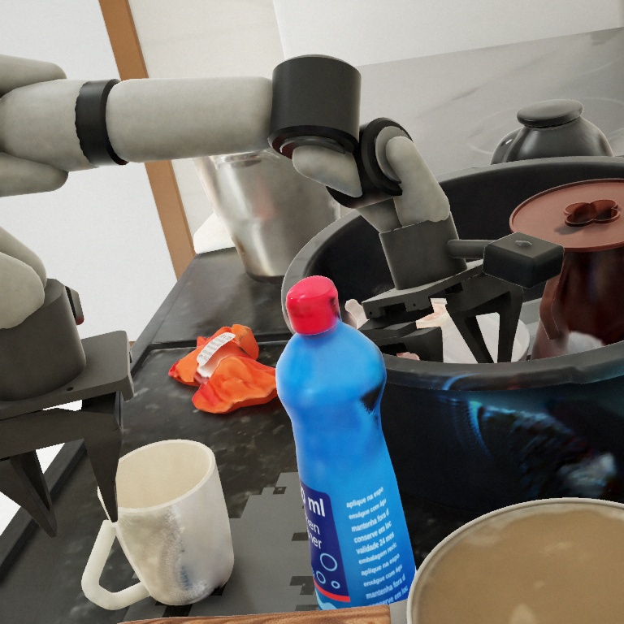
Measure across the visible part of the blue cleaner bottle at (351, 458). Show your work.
Physical size ≈ 5.6 cm
Endpoints: (298, 467), (389, 453)
Apparent size = √((389 − 298)² + (467 − 453)²) = 92 px
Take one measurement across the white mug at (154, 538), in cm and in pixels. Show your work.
Physical size ≈ 11.4 cm
Endpoints: (148, 444), (159, 601)
Apparent size = √((159 − 148)² + (601 − 444)²) = 157 px
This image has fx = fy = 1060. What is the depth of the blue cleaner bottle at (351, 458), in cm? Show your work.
Distance = focal length × physical size ÷ apparent size = 1060 × 5.6 ÷ 92 = 64.5 cm
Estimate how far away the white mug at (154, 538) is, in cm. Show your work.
Distance = focal length × physical size ÷ apparent size = 1060 × 11.4 ÷ 157 = 77.0 cm
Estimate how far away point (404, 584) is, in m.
0.669
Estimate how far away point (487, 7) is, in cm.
195.6
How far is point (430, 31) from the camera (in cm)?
199.7
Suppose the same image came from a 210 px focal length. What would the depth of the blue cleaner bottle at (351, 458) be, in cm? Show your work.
Distance = focal length × physical size ÷ apparent size = 210 × 5.6 ÷ 92 = 12.8 cm
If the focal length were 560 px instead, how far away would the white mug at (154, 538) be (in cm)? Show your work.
Distance = focal length × physical size ÷ apparent size = 560 × 11.4 ÷ 157 = 40.7 cm
